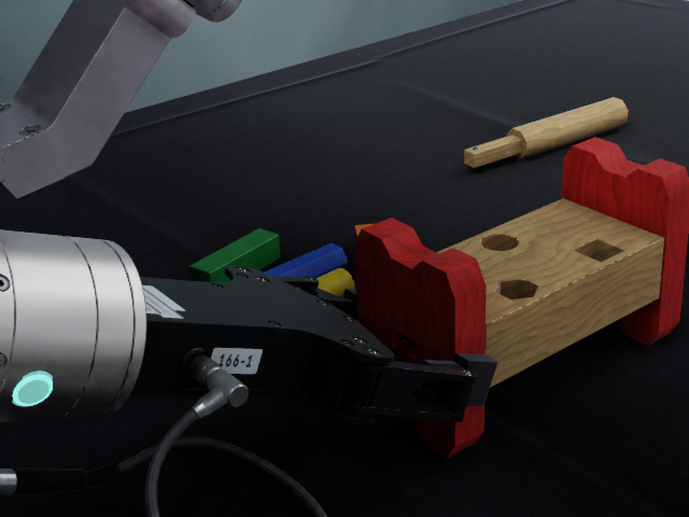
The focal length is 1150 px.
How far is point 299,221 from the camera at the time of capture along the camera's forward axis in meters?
0.663

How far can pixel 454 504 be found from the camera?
433 millimetres

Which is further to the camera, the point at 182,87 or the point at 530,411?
the point at 182,87

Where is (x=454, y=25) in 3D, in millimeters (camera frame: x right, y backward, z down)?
(97, -1013, -206)

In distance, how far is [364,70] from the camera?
35.80 inches

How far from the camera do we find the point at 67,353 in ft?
1.069

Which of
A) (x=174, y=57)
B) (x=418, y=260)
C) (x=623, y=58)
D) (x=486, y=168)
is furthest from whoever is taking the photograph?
(x=174, y=57)

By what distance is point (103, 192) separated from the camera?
713 millimetres

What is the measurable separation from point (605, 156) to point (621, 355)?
0.296 feet

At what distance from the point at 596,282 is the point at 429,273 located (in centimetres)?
8.7

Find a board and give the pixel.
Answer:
(543,275)

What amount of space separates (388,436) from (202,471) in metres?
0.077

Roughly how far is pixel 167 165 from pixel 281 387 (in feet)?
1.263

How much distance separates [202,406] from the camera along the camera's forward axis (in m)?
0.343

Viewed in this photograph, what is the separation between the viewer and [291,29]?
50.58 inches

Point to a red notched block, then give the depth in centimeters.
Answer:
(615, 194), 51.0 centimeters

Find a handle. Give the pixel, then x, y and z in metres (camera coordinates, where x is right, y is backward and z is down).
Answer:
(536, 134), at (0.121, -0.725, -0.079)

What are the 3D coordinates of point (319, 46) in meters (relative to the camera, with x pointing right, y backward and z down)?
(-0.029, -1.318, -0.243)

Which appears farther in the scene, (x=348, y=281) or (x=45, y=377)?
(x=348, y=281)

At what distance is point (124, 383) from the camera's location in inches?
13.49
